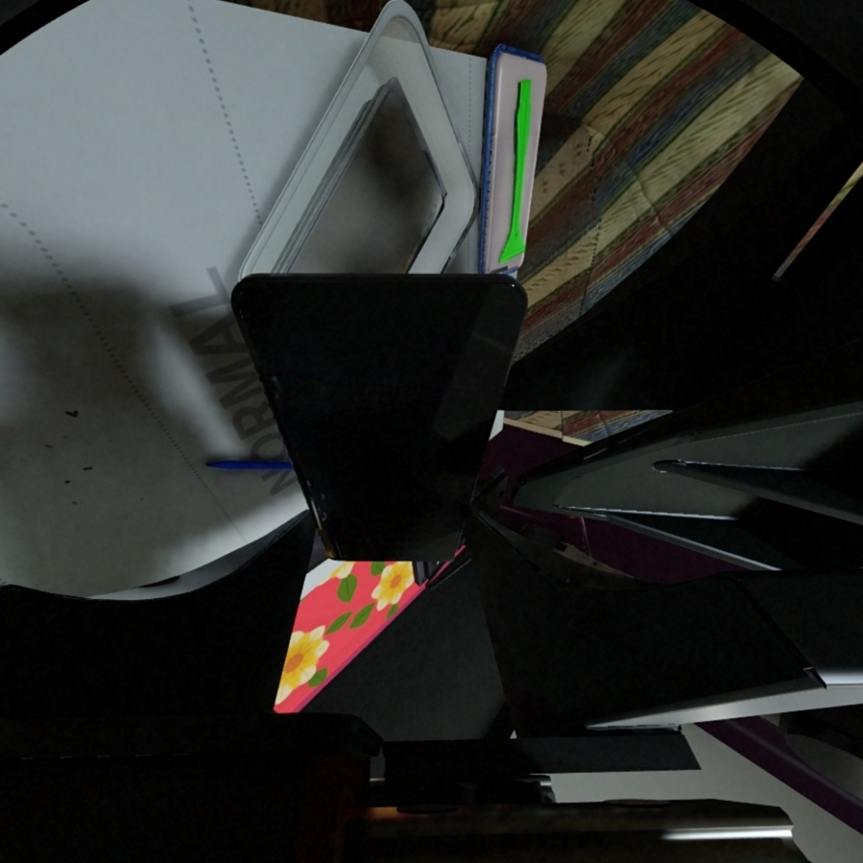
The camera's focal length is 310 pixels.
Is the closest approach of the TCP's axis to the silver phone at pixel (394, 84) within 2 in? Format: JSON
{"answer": false}
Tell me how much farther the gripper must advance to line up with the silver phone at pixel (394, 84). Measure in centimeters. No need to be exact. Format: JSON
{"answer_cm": 18}
